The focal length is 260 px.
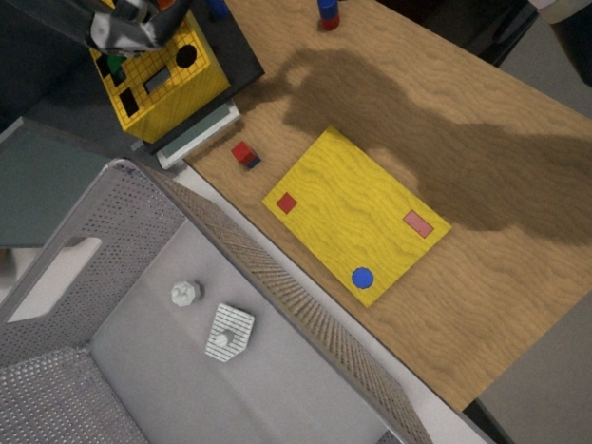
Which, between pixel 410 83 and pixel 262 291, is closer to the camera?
pixel 262 291

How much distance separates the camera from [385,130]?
276 mm

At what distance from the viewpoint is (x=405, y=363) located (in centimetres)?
25.7

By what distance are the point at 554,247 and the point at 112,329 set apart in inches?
19.22

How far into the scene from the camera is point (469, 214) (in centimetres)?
25.1

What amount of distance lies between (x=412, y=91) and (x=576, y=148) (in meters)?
0.149

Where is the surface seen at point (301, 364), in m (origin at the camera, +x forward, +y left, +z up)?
(0.277, -0.006, -0.150)

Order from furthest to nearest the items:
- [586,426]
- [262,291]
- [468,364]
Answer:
1. [586,426]
2. [468,364]
3. [262,291]

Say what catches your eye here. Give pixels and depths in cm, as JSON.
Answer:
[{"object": "yellow board", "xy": [329, 179], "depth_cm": 27.5}, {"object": "blue-red cylinder", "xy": [333, 14], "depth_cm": 27.6}, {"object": "grooved grey plate", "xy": [235, 325], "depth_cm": 28.1}, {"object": "grey octagonal block", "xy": [192, 294], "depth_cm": 28.4}, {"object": "red-blue square block", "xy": [246, 153], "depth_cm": 27.9}]

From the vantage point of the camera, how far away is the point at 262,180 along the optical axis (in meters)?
0.307

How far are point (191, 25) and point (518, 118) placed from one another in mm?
317

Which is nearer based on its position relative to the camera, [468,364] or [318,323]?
[318,323]

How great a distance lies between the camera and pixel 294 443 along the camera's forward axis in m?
0.272

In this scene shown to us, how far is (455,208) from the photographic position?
255 mm

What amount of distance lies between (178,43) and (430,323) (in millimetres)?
360

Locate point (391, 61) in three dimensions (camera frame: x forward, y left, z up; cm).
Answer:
(27.8, -10.1, 16.9)

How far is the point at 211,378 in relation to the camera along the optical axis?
29.9 centimetres

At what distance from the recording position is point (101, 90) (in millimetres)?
340
